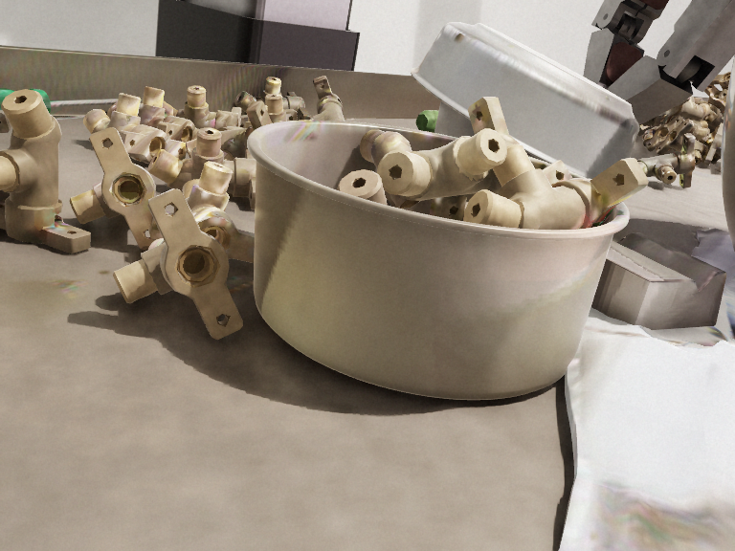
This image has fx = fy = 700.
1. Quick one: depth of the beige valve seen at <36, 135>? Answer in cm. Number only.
19.2
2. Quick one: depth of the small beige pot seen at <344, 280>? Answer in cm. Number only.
15.2
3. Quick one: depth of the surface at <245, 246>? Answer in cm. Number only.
21.1
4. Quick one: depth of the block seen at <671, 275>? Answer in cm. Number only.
20.9
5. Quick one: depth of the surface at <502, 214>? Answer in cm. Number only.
15.6
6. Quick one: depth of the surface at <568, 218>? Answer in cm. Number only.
16.7
